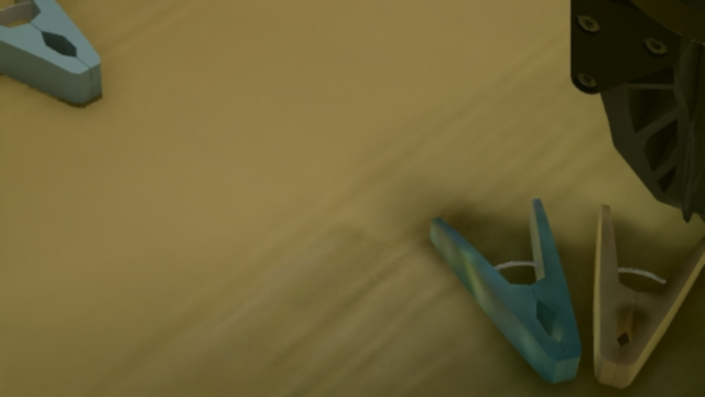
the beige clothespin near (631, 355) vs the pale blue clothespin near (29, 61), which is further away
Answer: The pale blue clothespin.
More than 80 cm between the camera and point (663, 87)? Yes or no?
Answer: No.
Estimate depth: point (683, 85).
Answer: 35.1 cm.
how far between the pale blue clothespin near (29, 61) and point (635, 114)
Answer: 17.3 cm.
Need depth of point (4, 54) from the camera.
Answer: 44.9 cm.
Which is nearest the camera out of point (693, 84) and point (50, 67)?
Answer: Point (693, 84).
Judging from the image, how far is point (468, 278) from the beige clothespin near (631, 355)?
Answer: 4.7 cm.
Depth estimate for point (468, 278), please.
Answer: 40.3 cm.
